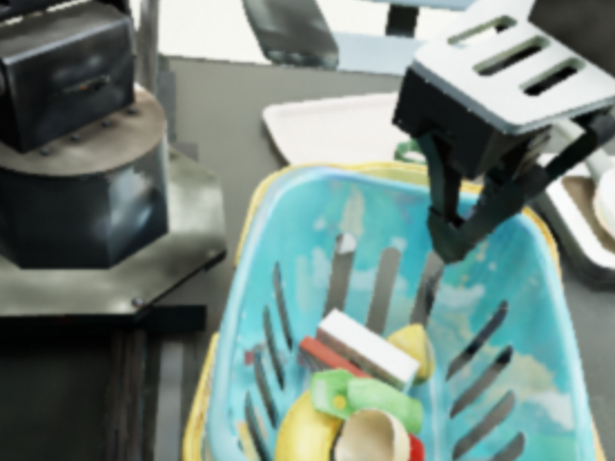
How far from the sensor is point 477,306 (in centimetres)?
45.2

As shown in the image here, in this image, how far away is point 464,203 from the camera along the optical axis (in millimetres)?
428

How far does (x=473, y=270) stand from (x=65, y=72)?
277mm

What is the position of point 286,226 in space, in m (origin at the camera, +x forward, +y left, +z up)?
(0.428, 0.011, 0.001)

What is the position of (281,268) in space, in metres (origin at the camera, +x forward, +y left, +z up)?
(0.438, 0.015, -0.025)

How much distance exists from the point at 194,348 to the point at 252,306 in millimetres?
126

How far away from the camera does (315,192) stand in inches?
16.95

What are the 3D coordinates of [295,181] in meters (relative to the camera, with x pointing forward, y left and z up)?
(0.415, 0.006, 0.028)

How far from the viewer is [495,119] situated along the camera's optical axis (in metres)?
0.200

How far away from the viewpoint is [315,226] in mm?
447

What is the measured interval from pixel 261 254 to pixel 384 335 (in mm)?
147

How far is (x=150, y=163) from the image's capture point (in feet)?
1.463

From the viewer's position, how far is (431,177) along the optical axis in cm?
28.4

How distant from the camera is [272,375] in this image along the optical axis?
420 millimetres

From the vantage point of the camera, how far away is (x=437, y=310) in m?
0.474
